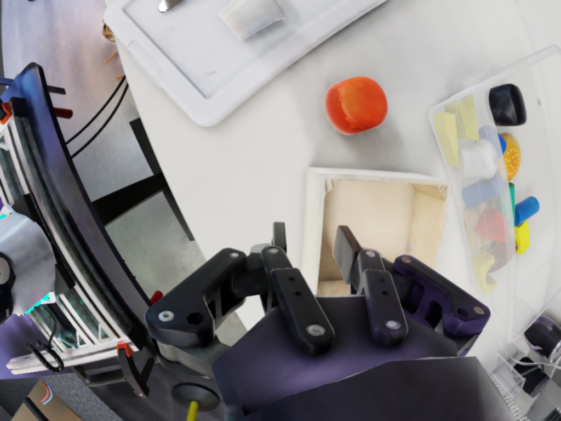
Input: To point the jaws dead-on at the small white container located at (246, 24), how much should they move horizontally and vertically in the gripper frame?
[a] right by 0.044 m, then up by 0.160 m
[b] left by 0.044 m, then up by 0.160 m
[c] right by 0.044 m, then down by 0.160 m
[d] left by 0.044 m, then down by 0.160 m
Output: b
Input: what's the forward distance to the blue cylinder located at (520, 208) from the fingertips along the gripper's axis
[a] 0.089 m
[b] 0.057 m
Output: a
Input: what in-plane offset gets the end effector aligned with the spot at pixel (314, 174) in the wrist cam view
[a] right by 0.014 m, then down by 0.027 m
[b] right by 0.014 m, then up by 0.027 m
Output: b
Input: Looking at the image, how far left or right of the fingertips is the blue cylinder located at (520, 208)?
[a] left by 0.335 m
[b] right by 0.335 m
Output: b
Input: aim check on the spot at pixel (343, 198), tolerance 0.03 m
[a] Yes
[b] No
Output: b
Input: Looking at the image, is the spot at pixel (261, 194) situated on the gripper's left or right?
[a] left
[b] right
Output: a
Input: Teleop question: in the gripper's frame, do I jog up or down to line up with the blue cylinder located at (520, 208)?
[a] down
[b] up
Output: a
